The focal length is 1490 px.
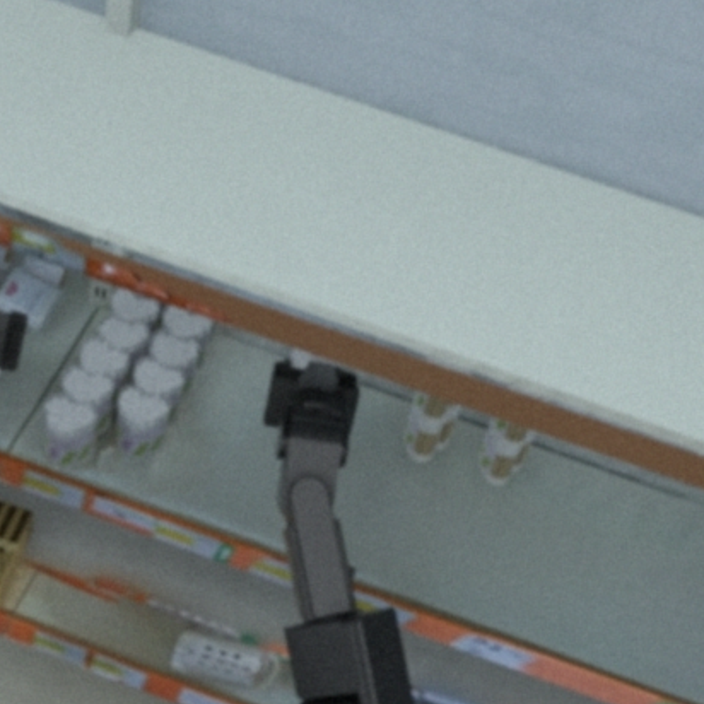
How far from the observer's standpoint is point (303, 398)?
1.650 m

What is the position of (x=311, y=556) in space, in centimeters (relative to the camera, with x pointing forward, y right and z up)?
(156.7, -4.2, -21.5)

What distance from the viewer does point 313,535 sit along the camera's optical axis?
5.151 feet

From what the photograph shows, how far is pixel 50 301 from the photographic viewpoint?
1.899m

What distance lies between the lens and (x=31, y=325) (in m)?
1.895

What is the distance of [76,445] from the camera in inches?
68.60

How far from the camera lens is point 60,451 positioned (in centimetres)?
174.2

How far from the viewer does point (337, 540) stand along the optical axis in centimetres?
157.4

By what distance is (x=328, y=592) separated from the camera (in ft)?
5.131

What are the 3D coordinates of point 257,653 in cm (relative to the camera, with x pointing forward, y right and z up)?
(203.7, -13.0, -41.5)

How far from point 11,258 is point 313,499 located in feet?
1.966

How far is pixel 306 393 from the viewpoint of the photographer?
1.668 meters

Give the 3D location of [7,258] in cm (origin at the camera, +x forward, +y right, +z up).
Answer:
(192.0, -44.6, 12.1)
